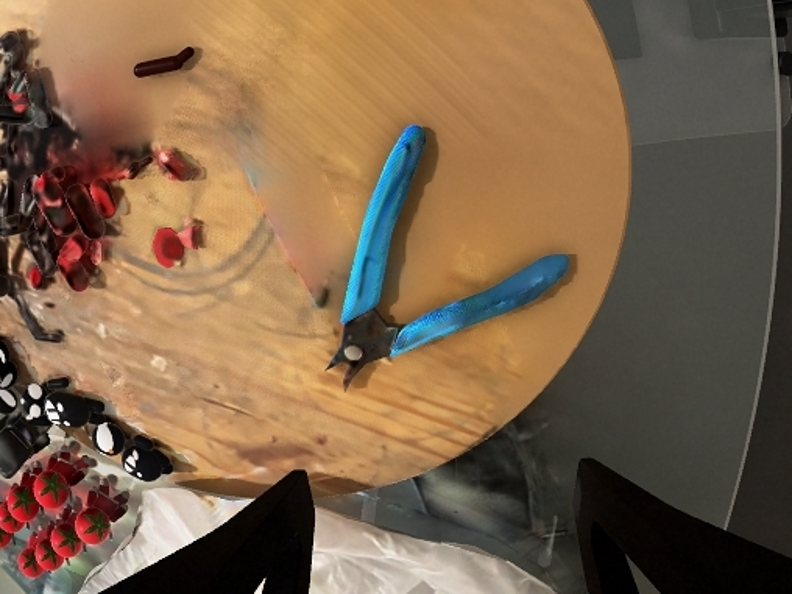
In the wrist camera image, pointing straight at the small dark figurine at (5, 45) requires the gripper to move up.
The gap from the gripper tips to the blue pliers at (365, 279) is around 132 millimeters.
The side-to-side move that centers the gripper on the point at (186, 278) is 120 millimeters to the left.
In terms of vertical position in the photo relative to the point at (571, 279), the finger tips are further down.
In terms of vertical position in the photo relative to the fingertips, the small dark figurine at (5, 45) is further up.
